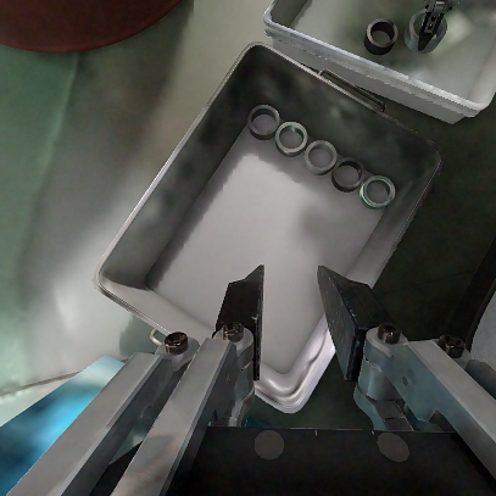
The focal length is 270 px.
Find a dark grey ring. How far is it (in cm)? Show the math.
Pixel: (373, 27)
Opposite edges: (366, 31), (394, 42)
Size in the image = √((394 − 366)² + (42 − 31)²) = 30 px
True size ≈ 5.1 cm
Distance = focal length × true size / size in the image = 270 × 5.1 / 30 = 45.9 cm
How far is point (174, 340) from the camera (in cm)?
6.3
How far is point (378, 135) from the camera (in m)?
0.375
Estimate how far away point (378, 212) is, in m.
0.445
